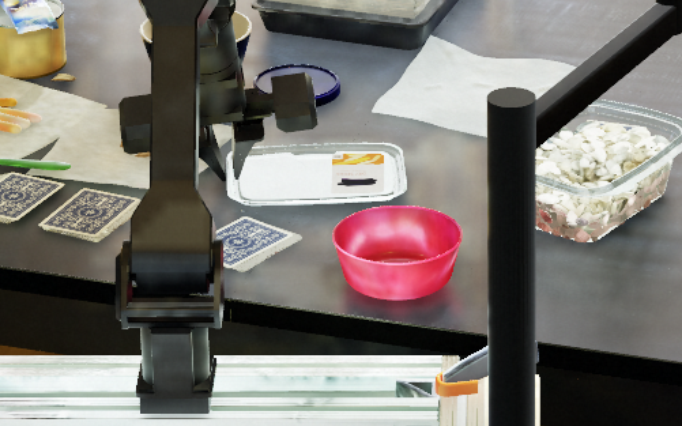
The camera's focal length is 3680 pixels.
[INFO] depth reading for the paper sheet at pixel (64,109): 3.7 meters
[INFO] the clear container at pixel (583,203) depth: 3.4 meters
[INFO] camera depth of the clear lid at pixel (268,185): 3.6 meters
[INFO] est. distance the paper sheet at pixel (64,109) to the clear container at pixel (583,203): 0.6 meters
[INFO] depth of the black napkin holder at pixel (377,27): 3.8 meters
[INFO] the surface at (656,391) distance from lens: 3.3 meters
